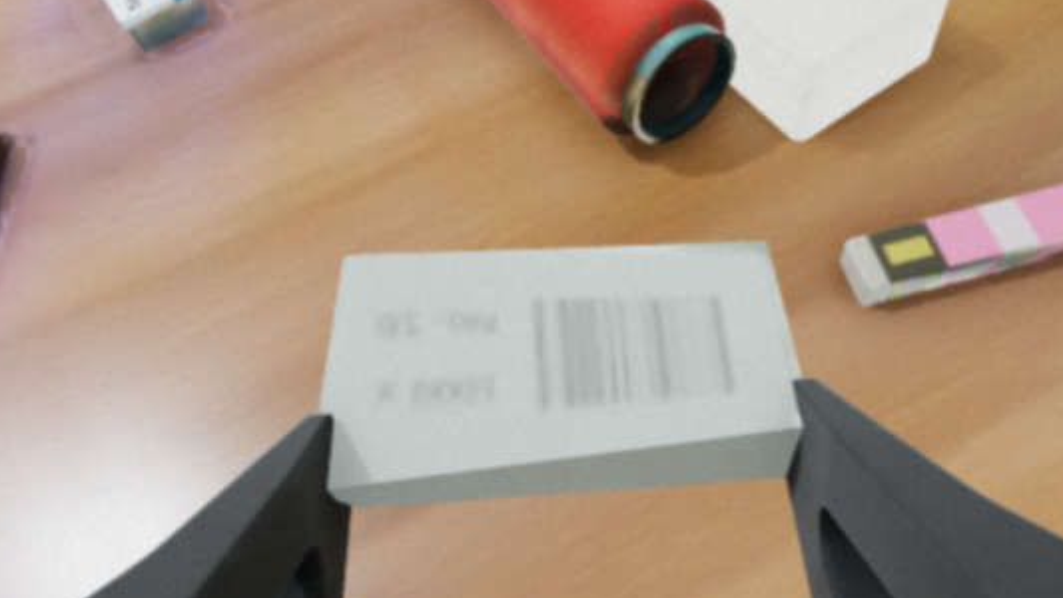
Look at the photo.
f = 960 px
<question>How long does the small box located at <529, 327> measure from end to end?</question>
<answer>5.6 cm.</answer>
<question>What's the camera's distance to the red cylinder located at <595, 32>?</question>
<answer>29.1 cm.</answer>
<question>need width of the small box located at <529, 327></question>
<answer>3.1 cm.</answer>
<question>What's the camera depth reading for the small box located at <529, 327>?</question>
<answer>11.7 cm.</answer>
